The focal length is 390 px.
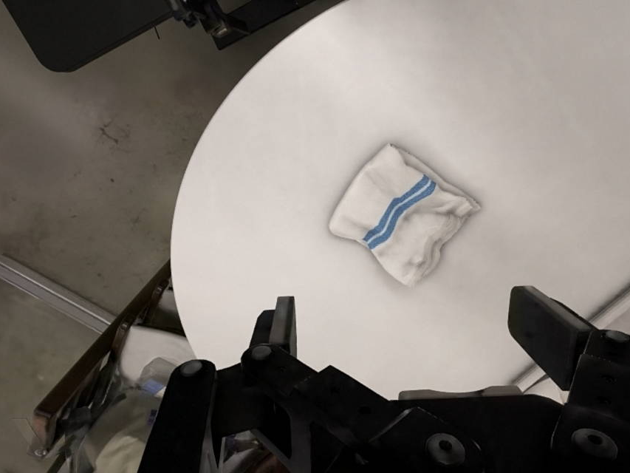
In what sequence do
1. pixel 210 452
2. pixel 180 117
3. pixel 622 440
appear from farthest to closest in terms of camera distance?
pixel 180 117 → pixel 210 452 → pixel 622 440

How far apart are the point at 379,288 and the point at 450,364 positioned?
7.56 inches

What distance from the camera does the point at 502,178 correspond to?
534 millimetres

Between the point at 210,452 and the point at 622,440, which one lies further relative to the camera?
the point at 210,452

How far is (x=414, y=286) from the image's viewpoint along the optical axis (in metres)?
0.612

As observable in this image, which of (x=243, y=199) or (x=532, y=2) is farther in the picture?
(x=243, y=199)

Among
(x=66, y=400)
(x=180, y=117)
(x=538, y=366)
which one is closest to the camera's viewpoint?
(x=538, y=366)

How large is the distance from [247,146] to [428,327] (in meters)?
0.403

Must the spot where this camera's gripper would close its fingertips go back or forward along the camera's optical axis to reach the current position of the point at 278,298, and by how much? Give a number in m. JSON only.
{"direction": "back", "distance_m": 0.021}

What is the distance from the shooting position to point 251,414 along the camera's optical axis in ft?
0.352

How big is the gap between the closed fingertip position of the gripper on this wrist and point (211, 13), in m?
0.448

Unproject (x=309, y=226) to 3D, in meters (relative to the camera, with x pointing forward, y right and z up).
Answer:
(0.589, -0.009, 0.015)

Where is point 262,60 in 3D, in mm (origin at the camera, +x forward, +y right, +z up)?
(503, -67, 226)

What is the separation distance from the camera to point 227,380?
0.356 feet

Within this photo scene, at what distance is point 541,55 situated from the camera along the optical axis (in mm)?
472

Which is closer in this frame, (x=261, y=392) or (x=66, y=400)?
(x=261, y=392)

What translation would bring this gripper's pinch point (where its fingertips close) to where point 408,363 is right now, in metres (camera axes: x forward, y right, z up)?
(0.502, 0.125, -0.191)

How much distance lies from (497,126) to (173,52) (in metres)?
1.067

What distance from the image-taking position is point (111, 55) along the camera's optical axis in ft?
4.058

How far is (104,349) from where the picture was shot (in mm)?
896

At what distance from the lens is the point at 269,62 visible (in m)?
0.504

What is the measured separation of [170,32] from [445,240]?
1.091 meters

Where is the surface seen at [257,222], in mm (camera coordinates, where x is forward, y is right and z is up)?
(594, -87, 21)

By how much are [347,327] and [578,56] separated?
489 millimetres

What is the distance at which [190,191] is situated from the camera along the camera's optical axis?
1.916 feet

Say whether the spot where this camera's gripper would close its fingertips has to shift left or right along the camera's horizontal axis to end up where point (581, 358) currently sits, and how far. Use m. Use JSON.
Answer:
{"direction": "right", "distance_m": 0.030}

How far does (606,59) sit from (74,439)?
1.165 m
